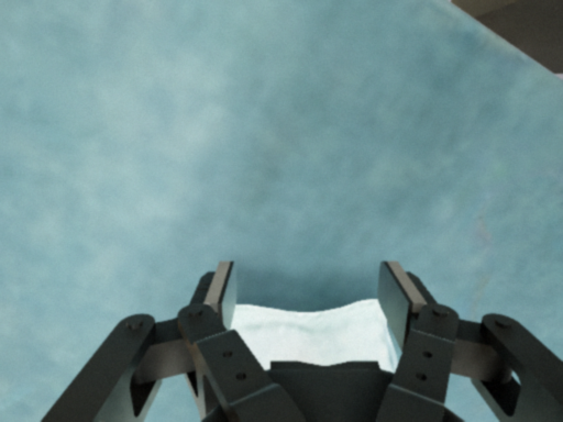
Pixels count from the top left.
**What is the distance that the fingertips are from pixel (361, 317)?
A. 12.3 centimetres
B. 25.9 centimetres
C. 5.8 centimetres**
C. 5.8 centimetres

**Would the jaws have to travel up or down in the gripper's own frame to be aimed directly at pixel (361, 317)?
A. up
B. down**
B. down

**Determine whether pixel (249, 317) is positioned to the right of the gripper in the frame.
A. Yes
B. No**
B. No

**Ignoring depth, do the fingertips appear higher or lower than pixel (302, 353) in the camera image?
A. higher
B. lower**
A. higher

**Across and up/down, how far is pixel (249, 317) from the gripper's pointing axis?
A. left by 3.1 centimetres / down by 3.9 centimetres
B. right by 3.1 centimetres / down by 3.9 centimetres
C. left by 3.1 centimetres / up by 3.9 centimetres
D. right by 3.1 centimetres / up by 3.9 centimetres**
A. left by 3.1 centimetres / down by 3.9 centimetres

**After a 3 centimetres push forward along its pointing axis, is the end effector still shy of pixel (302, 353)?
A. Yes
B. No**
B. No

